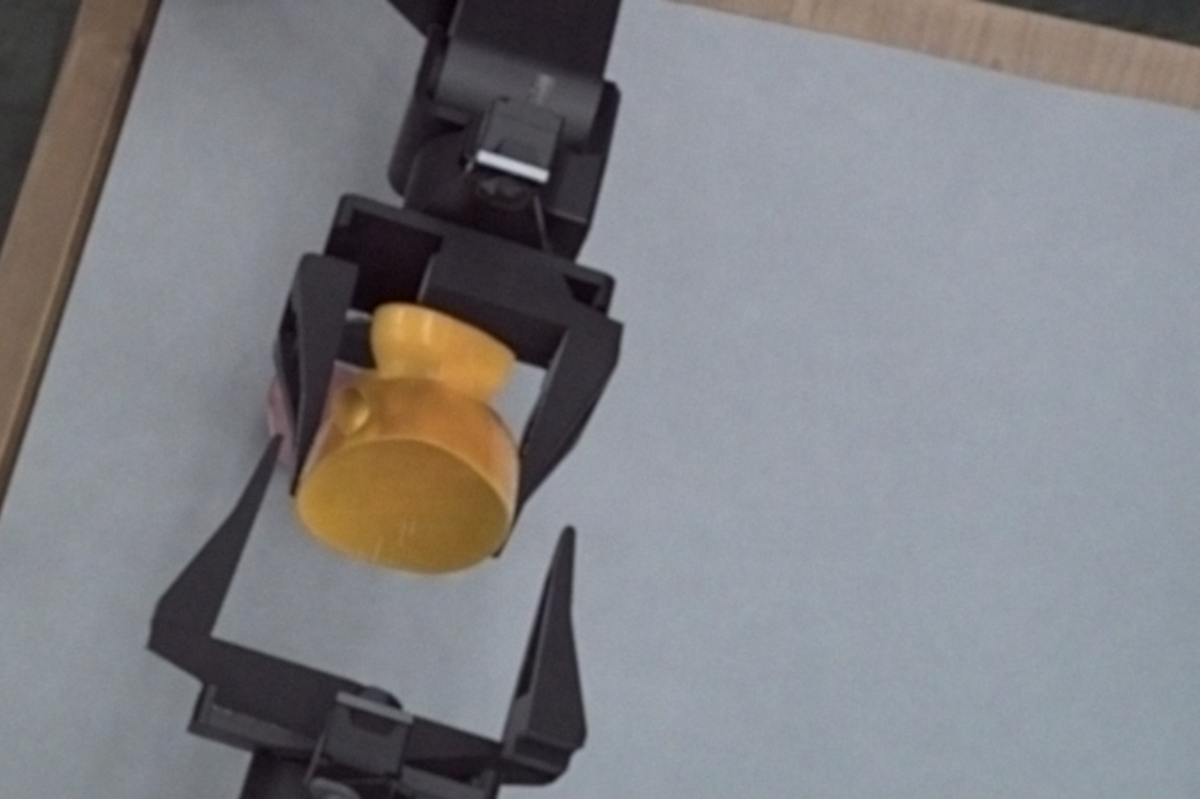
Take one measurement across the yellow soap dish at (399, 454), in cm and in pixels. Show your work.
Real size ≈ 6.6 cm
Opposite edges: (329, 412), (517, 475)
Size in pixels = √((517 - 329)² + (475 - 412)²) = 198 px
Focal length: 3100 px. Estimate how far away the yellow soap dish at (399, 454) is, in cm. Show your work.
Distance from the camera = focal length · real size / size in pixels = 3100 · 6.6 / 198 = 103.3 cm
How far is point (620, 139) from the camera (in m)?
1.32
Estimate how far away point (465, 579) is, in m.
1.25
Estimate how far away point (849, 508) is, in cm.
126.2
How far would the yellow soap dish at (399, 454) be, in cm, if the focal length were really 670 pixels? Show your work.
Distance from the camera = focal length · real size / size in pixels = 670 · 6.6 / 198 = 22.3 cm
